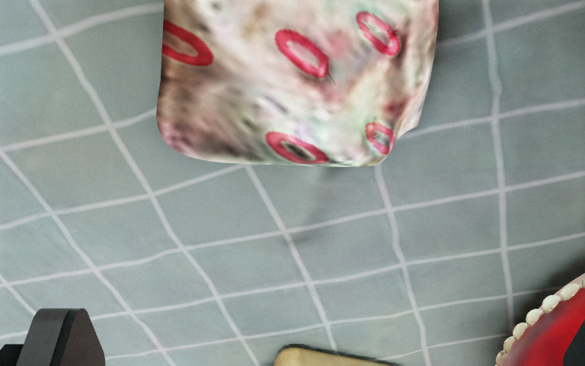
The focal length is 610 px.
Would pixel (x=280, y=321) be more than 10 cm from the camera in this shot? yes
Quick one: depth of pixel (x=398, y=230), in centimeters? 27.5 cm or so.
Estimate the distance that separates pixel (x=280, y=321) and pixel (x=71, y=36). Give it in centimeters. Close to 18.4 cm.
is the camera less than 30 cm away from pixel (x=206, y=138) yes
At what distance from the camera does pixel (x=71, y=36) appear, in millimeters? Pixel (x=71, y=36) sits about 208 mm away.
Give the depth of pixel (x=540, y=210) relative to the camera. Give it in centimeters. About 26.5 cm.
